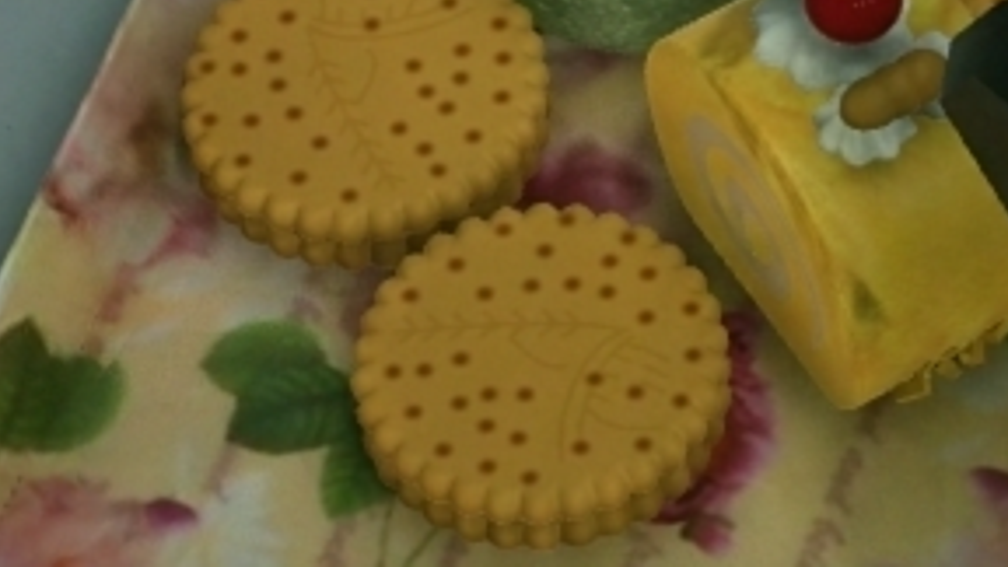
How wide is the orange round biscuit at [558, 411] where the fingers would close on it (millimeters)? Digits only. 48
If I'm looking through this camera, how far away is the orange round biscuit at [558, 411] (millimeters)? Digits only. 1131
